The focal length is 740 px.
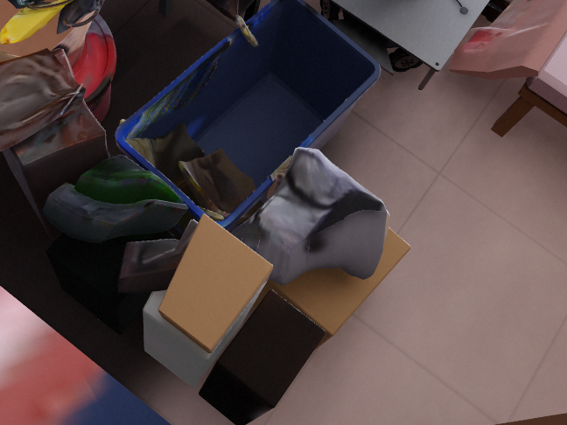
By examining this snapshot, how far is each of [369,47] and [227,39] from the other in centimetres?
63.1

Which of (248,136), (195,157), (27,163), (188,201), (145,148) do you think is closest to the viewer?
(27,163)

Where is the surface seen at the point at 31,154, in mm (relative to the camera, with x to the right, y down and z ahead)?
(-599, -138, 1743)

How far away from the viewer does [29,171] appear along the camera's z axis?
1781 mm

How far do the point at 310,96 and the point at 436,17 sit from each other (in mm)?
491

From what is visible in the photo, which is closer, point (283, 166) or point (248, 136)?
point (283, 166)

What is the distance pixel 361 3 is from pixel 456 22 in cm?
32.3

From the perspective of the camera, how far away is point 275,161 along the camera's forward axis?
2494 millimetres

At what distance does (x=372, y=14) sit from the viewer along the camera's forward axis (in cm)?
243.1

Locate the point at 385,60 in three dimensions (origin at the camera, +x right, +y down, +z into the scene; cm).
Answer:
(35.0, -52.3, 256.1)

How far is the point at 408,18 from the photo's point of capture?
2.448 meters

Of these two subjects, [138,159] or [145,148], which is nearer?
[138,159]

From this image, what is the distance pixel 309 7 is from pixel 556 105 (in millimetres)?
845

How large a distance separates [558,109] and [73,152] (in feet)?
5.016

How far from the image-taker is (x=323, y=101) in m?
2.503

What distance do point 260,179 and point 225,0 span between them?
0.591 meters

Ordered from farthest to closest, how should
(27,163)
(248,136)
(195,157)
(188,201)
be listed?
(248,136)
(195,157)
(188,201)
(27,163)

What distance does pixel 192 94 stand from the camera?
7.132 ft

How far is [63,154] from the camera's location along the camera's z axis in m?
1.794

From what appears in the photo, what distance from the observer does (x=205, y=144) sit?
2.471 m

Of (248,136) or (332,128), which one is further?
(248,136)

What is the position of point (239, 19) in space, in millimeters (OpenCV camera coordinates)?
(-127, -555, 2115)

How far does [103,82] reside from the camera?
2.167 metres
